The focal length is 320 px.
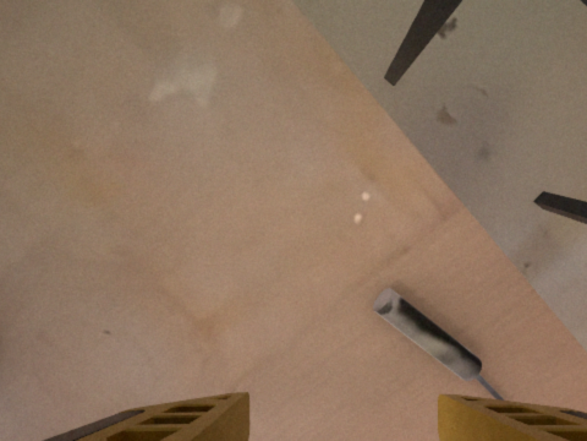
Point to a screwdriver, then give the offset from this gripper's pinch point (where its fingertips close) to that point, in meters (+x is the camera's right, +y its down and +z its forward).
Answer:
(467, 365), offset (0.148, 0.073, 0.184)

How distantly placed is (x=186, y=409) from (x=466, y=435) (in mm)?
73

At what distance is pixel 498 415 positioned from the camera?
0.221 feet

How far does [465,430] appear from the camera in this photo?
0.259ft

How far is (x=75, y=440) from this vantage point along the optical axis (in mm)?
58

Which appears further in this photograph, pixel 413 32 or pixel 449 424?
pixel 413 32

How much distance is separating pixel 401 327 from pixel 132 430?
0.881 feet

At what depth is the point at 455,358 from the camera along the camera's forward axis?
286mm

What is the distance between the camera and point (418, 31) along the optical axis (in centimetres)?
52.6

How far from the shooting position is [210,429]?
6.5 centimetres

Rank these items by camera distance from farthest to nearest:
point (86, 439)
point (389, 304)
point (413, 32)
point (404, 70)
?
point (404, 70), point (413, 32), point (389, 304), point (86, 439)

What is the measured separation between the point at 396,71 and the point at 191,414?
2.963 ft

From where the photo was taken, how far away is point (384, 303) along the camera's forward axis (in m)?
0.288

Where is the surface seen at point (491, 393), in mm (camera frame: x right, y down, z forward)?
(201, 175, 305)

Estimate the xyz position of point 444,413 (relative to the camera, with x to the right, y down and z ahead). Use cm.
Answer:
(4.7, 5.9, 9.4)

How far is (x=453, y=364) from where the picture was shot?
0.944 feet

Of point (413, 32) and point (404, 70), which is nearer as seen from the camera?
point (413, 32)

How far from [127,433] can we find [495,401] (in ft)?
0.298
